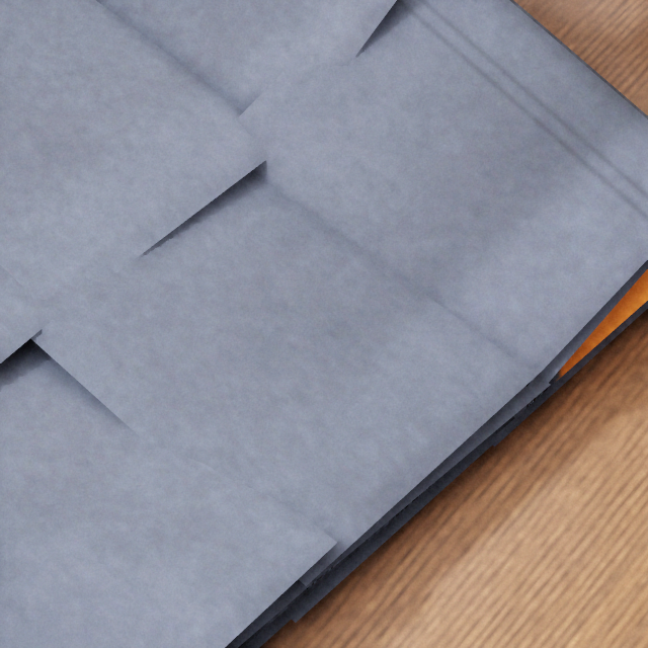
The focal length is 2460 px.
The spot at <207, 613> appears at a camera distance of 51 centimeters.
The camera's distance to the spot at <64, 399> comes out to 54 centimeters.
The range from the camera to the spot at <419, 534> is 55 centimeters.
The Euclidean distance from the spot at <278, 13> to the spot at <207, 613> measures 15 centimeters.
